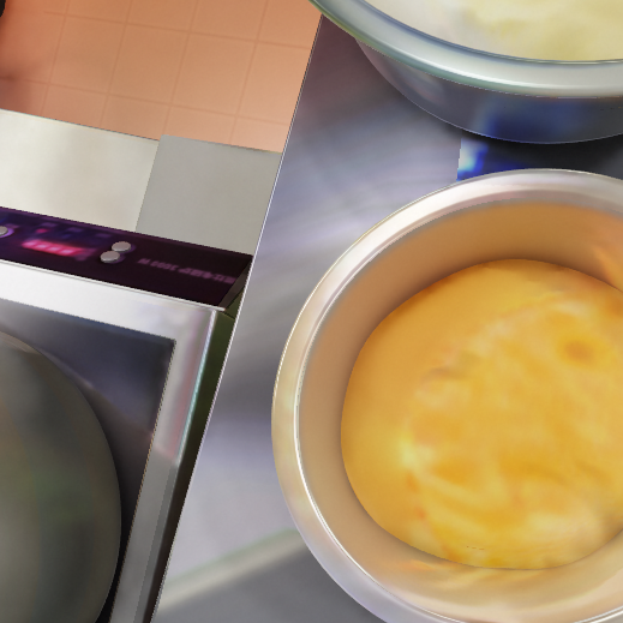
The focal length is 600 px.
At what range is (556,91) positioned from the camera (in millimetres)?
224

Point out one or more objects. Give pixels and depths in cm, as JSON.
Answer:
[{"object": "yellow-orange food", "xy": [538, 409], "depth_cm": 27.5}]

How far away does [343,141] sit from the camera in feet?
1.20

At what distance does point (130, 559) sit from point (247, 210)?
33.3 cm

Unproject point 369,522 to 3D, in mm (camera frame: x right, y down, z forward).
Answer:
(29, 106, 282)

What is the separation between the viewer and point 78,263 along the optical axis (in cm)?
49.5

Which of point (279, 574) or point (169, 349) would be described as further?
point (169, 349)

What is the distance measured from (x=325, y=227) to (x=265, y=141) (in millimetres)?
946

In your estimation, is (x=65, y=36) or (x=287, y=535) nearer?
(x=287, y=535)

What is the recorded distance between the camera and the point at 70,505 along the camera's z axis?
0.34 metres

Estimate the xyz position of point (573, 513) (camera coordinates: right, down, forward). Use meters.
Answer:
(0.123, 0.096, 0.270)

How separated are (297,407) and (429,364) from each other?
0.07 m

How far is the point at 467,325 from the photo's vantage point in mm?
293

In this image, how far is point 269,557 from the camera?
1.068 ft

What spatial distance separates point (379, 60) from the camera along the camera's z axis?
0.31 metres

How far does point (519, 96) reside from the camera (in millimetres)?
264

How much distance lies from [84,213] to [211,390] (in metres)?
0.33

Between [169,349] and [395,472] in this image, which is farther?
[169,349]
